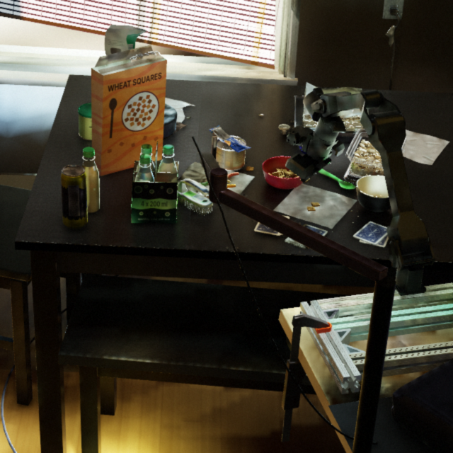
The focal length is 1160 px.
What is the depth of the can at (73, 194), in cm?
278.4
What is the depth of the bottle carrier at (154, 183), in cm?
290.0
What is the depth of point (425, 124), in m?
3.362
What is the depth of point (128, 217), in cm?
285.2
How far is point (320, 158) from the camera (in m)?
2.875
